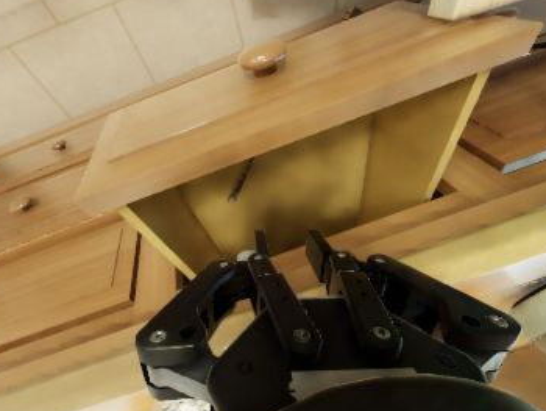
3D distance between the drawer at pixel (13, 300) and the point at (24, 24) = 77.4 centimeters
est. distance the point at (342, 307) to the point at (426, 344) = 2.8 centimeters
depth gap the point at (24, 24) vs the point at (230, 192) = 26.1 centimeters
